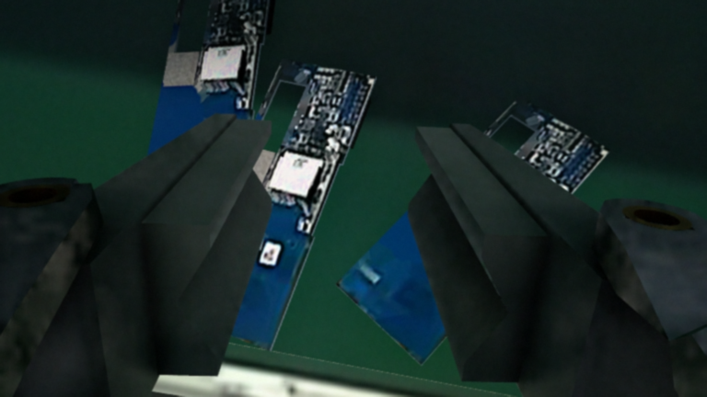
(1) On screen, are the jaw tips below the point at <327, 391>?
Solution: No.
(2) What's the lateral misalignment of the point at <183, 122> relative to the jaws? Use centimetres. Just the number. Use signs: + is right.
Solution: -5.5
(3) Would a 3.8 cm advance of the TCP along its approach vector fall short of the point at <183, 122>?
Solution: Yes.
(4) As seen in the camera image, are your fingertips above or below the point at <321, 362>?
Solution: Above.
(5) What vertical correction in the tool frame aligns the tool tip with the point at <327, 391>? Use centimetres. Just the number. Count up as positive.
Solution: -7.7
